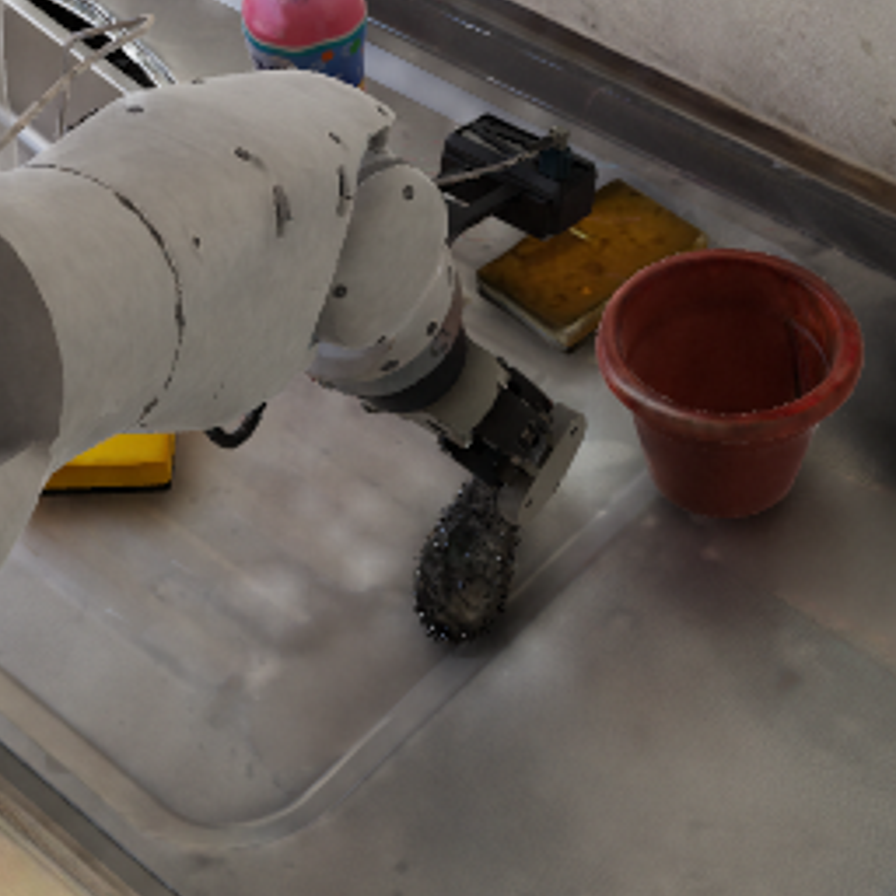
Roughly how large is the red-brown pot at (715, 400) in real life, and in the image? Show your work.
True size ≈ 12.9 cm
Edge pixels: (647, 475), (787, 259)
Apparent size = √((787 − 647)² + (475 − 259)²) = 257 px
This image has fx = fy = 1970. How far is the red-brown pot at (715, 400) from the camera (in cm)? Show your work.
Distance from the camera = focal length × true size / apparent size = 1970 × 12.9 / 257 = 98.9 cm
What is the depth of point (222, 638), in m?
0.960
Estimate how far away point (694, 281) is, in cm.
100.0
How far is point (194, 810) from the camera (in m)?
0.893
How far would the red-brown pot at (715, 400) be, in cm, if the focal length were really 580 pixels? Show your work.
Distance from the camera = focal length × true size / apparent size = 580 × 12.9 / 257 = 29.1 cm
